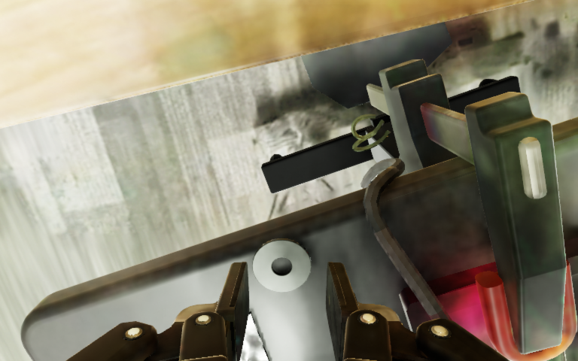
How far am I from the washer, measured at the fingertips? -> 8mm.
For alignment with the spot at (302, 338), what lateral step should the arm take? -> Right by 7mm.
For a student exercise: find the displacement, in the gripper frame, from the fingertips to the spot at (12, 15). -> Left by 150mm; up by 115mm; forward by 83mm.
am i left of the spot at (388, 292)
(Y/N) -> Y.
How big a vertical shift, in the end effector's frame, aims the gripper at the spot at (388, 292)? -> Down by 9mm.
How far ahead along the tool axis is the spot at (302, 338) from the TCP? -> 10mm.
